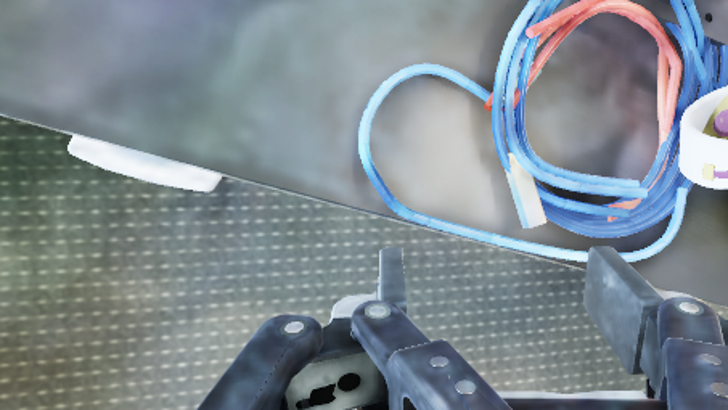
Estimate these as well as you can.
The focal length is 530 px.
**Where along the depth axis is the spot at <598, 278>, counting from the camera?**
15.5cm

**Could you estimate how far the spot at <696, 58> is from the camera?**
31.6cm

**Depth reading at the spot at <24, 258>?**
87.0cm

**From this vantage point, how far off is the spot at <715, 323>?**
11.2cm

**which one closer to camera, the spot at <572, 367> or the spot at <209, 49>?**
the spot at <209, 49>

